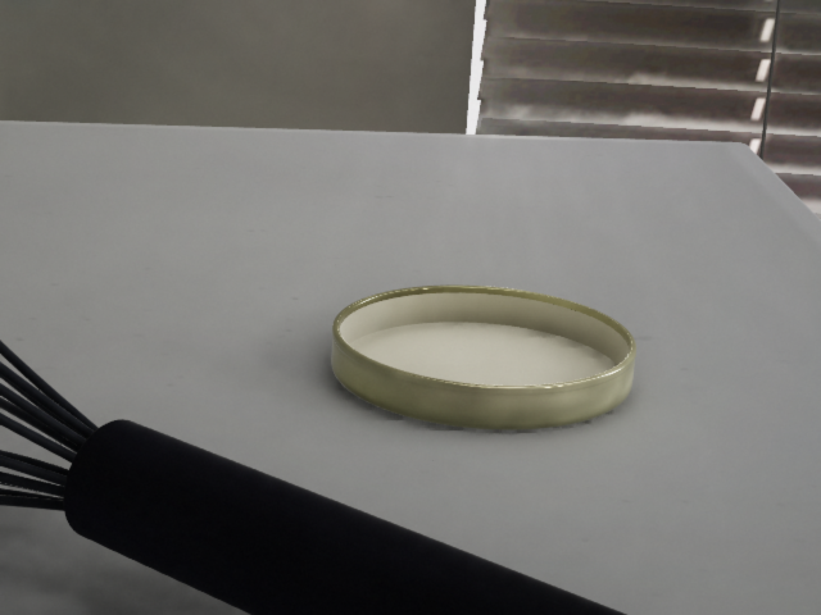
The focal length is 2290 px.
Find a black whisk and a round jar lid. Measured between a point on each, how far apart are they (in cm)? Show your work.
Black whisk: pixel (268, 518), depth ≈ 36.2 cm
Round jar lid: pixel (511, 386), depth ≈ 46.9 cm
Offset across the image ≈ 4.6 cm
Depth offset = 46.9 - 36.2 = 10.7 cm
Distance = √(offset across the image² + depth offset²) = √(4.6² + 10.7²) = 11.6 cm
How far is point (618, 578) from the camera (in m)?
0.408
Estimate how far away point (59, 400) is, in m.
0.399
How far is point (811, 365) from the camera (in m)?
0.522
